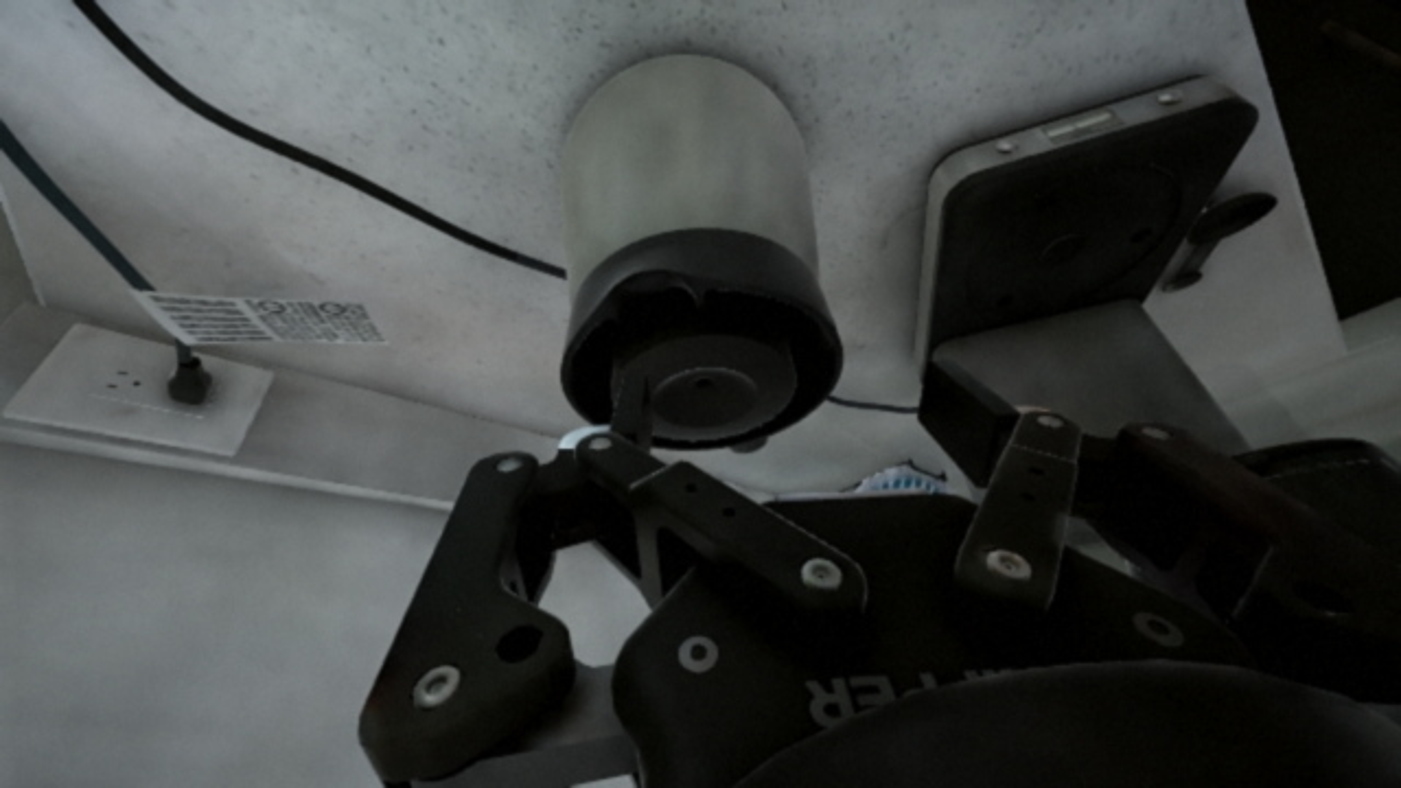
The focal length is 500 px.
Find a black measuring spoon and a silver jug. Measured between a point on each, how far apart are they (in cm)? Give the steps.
Black measuring spoon: at (1205, 235), depth ≈ 40.9 cm
Silver jug: at (638, 184), depth ≈ 22.3 cm
Difference in the image plane ≈ 44.3 cm
Depth difference = 40.9 - 22.3 = 18.6 cm
Distance = sqrt(difference in the image plane^2 + depth difference^2) = sqrt(44.3^2 + 18.6^2) = 48.0 cm
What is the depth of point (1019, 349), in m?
0.416
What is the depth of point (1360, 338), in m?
0.583
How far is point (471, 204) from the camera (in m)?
0.343
